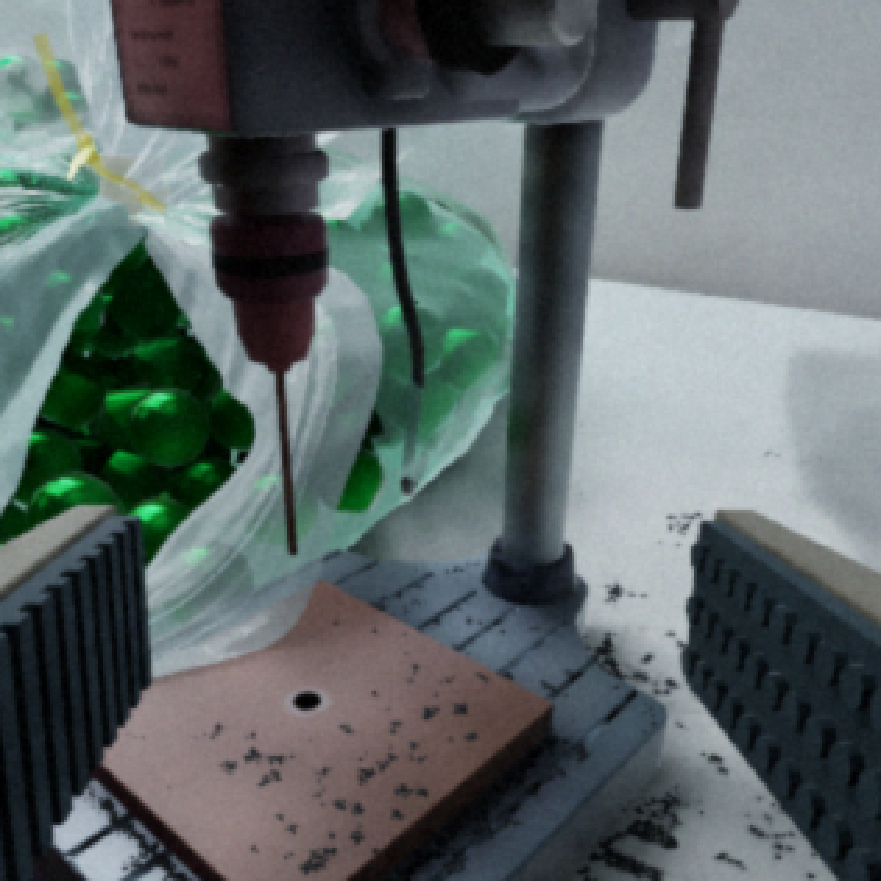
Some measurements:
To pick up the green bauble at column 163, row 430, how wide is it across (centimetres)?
About 3.6 centimetres.
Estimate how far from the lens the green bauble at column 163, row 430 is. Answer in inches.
About 16.1 inches.
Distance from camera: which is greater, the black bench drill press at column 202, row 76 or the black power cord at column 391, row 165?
The black power cord.
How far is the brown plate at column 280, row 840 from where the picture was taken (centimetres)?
About 22.8 centimetres.
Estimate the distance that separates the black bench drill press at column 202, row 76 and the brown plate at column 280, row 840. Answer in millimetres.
About 179 millimetres.
